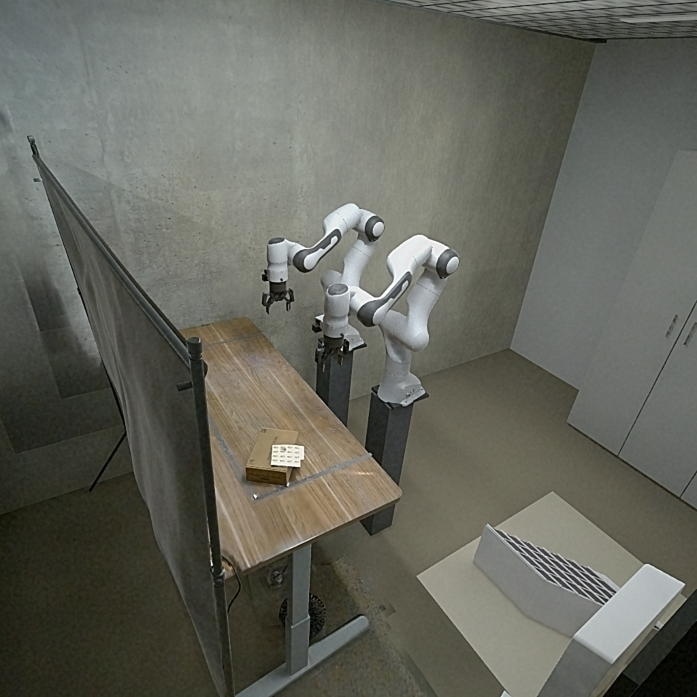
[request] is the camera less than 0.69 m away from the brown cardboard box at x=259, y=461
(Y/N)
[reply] N
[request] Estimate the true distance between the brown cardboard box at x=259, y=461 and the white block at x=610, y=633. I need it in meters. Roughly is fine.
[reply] 1.3
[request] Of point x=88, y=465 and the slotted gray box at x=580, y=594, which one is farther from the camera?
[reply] point x=88, y=465
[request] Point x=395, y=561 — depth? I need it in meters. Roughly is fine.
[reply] 2.3
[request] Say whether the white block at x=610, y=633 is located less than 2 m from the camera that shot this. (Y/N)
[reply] Y
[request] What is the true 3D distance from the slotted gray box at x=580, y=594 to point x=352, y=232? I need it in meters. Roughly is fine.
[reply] 2.2
